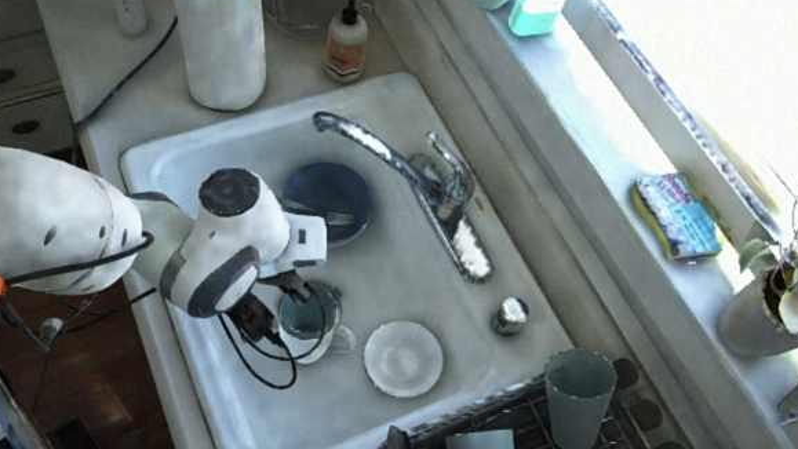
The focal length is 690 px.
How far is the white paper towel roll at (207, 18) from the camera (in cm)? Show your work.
Actual size ~ 12.9 cm
Edges: (179, 24), (261, 9)
Size in pixels = sqrt((261 - 179)**2 + (24 - 9)**2) = 83 px
Depth = focal length * actual size / size in pixels = 690 * 12.9 / 83 = 107.2 cm
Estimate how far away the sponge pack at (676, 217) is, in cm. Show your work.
Actual size ~ 13.5 cm
Edges: (651, 173), (706, 267)
Size in pixels = sqrt((706 - 651)**2 + (267 - 173)**2) = 109 px
Depth = focal length * actual size / size in pixels = 690 * 13.5 / 109 = 85.5 cm
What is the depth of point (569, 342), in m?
1.07
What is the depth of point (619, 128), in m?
0.94
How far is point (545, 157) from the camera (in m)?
1.07
